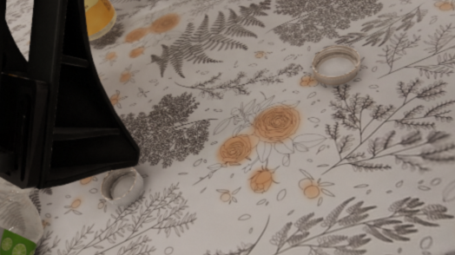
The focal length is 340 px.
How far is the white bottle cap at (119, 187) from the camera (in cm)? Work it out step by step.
Real size ≈ 3.2 cm
Opposite edges: (107, 200), (136, 171)
Size in pixels = sqrt((136 - 107)^2 + (200 - 171)^2) = 41 px
Depth = focal length * real size / size in pixels = 340 * 3.2 / 41 = 26.5 cm
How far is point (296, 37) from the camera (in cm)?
34.2
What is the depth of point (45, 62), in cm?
15.2
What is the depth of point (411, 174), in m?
0.225
